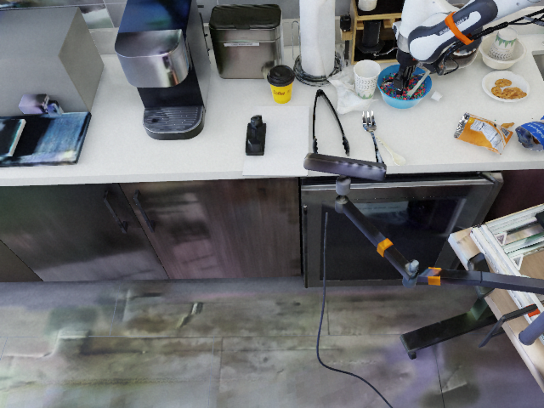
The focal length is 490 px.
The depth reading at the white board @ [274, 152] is 1.55 m.
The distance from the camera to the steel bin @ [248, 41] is 1.61 m.
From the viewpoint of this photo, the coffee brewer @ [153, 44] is 1.37 m away.
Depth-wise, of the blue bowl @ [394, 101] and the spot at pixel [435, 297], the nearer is the blue bowl @ [394, 101].
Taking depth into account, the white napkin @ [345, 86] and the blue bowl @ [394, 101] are 0.19 m apart.
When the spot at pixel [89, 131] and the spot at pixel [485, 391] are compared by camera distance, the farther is the spot at pixel [485, 391].
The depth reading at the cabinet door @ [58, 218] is 1.78 m.
